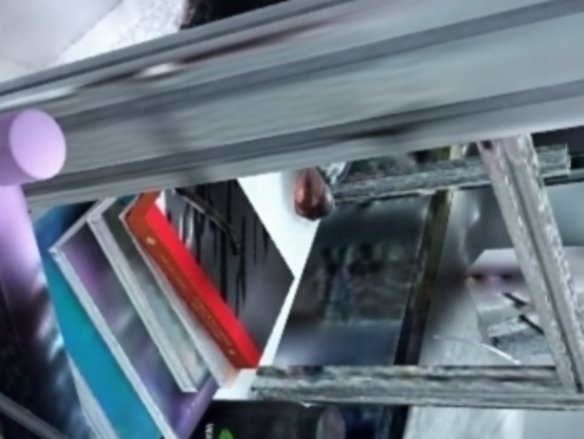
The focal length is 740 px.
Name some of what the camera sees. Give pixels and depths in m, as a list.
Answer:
- purple book (174, 408): 0.792 m
- stacked book (129, 260): 0.724 m

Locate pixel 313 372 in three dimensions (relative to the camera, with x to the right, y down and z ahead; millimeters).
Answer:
(31, 219, 1048)

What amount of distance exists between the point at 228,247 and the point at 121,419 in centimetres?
20.7

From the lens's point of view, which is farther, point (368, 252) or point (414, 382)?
point (368, 252)

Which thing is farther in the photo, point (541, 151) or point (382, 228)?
point (382, 228)

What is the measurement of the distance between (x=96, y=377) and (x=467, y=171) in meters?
0.739

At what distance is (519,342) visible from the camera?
1599 millimetres

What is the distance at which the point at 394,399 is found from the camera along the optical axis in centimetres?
98.7

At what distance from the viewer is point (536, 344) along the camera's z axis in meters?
1.582

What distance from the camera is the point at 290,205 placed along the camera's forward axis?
1235mm

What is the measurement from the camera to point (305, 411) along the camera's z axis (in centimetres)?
80.9

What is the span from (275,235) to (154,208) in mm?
507

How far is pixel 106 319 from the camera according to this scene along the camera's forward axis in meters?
0.720

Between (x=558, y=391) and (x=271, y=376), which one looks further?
(x=271, y=376)

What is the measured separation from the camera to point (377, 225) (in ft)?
5.453

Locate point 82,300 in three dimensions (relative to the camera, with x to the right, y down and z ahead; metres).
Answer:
(-0.202, 0.079, 0.715)

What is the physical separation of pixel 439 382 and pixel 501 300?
2.346 ft

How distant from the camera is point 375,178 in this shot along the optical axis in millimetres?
1340
